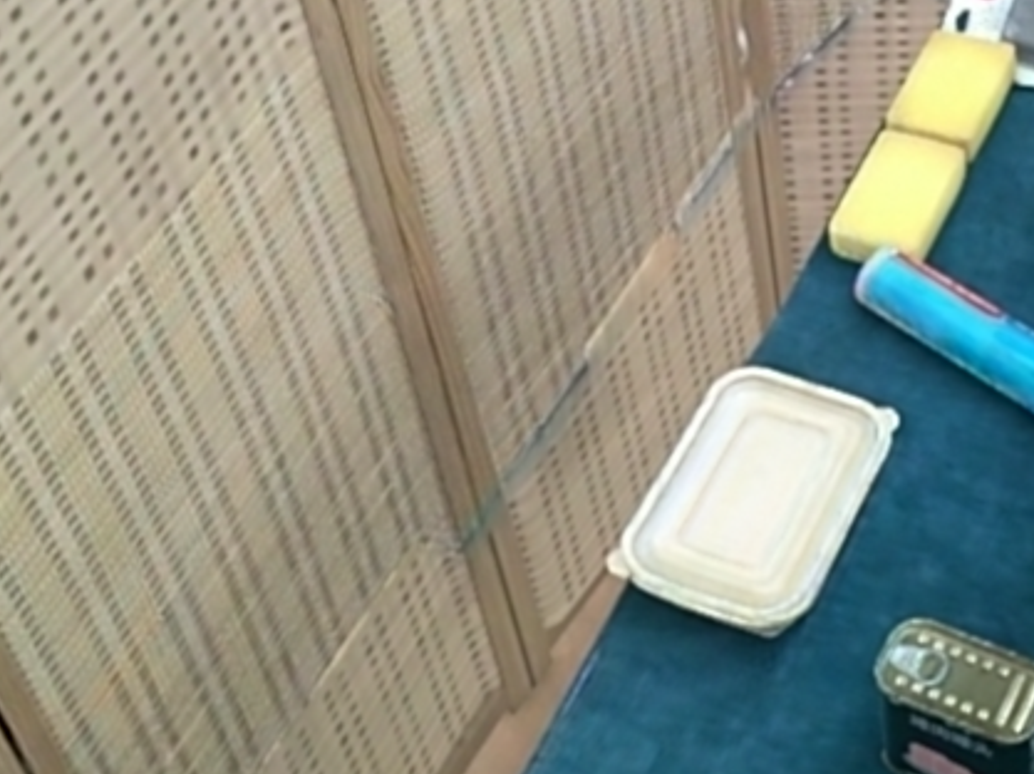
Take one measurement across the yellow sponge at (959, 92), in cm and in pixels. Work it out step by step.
Real span: about 7.2 cm
Edge pixels: (912, 70), (999, 111)
Span in pixels = sqrt((999 - 912)^2 + (111 - 70)^2) = 96 px
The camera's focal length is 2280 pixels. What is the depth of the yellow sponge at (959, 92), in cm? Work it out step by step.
Depth = focal length * real span / span in pixels = 2280 * 7.2 / 96 = 171.0 cm
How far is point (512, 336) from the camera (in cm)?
201.8
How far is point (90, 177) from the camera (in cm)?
147.4
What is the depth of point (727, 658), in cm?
140.4
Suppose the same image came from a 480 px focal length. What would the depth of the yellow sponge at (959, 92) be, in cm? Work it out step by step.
Depth = focal length * real span / span in pixels = 480 * 7.2 / 96 = 36.0 cm
